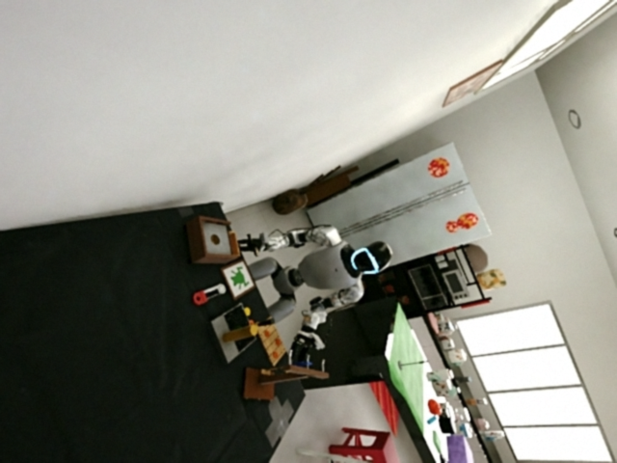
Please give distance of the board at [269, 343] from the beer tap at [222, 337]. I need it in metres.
0.254 metres.
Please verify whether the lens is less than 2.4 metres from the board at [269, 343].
Yes.
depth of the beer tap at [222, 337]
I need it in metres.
0.899 metres.
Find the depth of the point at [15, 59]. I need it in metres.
0.249 metres.
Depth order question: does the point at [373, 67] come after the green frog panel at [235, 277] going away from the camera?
No.
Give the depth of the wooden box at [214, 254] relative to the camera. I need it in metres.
0.917 metres.
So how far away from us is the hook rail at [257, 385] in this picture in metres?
0.962 metres.
